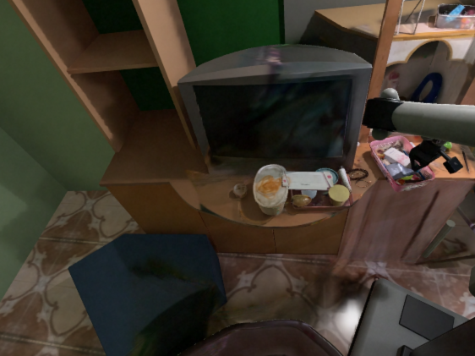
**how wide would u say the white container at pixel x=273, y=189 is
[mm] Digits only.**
129

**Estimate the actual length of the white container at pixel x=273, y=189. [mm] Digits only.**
201

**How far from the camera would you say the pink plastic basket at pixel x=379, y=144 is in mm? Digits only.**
1149

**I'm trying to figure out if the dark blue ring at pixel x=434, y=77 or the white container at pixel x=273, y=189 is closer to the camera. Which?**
white container

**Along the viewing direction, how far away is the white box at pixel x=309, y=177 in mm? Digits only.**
1039

